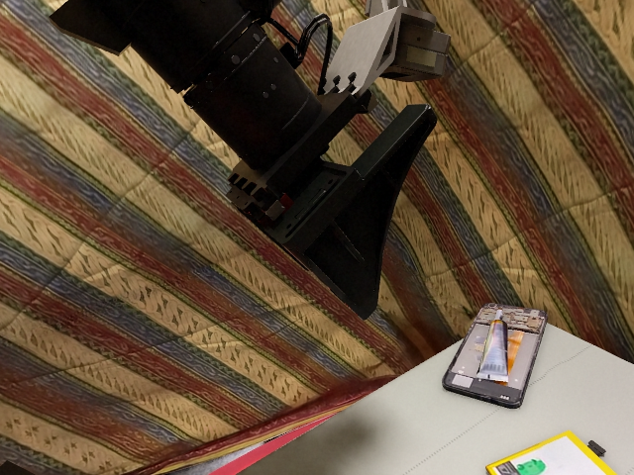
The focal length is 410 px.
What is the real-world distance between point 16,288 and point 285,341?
349 millimetres

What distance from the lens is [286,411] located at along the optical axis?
2.161 ft

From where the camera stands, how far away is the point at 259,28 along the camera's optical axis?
0.208 meters

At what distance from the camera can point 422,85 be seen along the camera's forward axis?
52.2 cm

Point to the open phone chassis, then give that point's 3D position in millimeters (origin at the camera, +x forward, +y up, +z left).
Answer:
(456, 379), at (418, -146, -143)

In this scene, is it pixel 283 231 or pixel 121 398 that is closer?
pixel 283 231

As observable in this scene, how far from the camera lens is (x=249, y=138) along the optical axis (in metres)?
0.216

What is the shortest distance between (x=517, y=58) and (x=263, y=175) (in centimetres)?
35.6

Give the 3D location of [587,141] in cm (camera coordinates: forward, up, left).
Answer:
(39.7, 9.4, -26.4)

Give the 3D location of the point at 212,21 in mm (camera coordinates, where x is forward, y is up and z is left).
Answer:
(188, 100, 48)

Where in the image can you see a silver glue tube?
(497, 365)

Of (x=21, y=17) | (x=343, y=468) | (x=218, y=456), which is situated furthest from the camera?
(x=218, y=456)

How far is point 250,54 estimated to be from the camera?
19.9 centimetres

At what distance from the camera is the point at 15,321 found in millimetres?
471

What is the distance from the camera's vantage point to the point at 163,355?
55.1 centimetres

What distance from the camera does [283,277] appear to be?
58.8 cm

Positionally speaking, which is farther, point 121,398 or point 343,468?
point 121,398

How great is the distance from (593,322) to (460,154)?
0.239m

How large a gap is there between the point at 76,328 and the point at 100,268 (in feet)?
0.275
